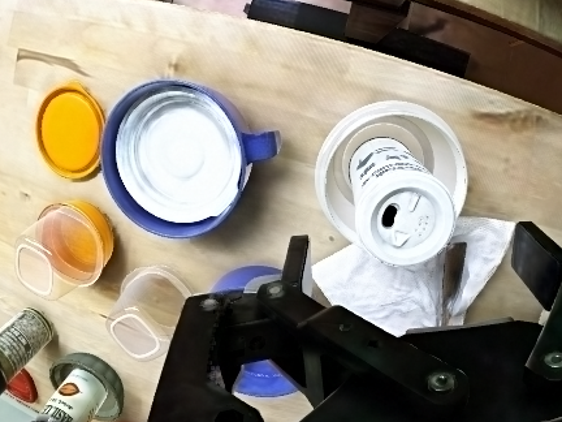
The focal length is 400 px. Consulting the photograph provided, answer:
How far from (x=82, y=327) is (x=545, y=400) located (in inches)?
16.58

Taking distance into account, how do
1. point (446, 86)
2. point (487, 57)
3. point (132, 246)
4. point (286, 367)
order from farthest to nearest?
1. point (487, 57)
2. point (132, 246)
3. point (446, 86)
4. point (286, 367)

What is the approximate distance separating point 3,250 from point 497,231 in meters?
0.484

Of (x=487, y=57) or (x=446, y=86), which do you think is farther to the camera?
(x=487, y=57)

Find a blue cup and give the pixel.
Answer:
[266,147]

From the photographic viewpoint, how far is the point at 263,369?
13.22 inches

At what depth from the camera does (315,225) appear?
30.9 centimetres

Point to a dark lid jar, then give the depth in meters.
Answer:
(76, 396), 0.344 meters

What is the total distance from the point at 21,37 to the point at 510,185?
0.446m

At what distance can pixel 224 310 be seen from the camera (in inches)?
4.26

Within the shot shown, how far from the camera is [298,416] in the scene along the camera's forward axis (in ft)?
1.241

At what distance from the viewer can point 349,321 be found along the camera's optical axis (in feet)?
0.303

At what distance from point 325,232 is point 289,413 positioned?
20.6 cm

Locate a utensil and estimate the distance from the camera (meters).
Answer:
(446, 309), 0.303 meters

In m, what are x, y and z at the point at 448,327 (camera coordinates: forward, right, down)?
(0.094, 0.042, 0.031)

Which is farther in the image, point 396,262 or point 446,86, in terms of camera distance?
point 446,86

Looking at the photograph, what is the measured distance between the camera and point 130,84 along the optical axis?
0.294 metres

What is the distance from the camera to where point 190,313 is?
0.352 ft

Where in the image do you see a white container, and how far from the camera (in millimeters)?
[406,190], 179 millimeters

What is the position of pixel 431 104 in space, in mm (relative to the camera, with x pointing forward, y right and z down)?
(268, 108, -76)

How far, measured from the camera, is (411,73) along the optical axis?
26.3 cm
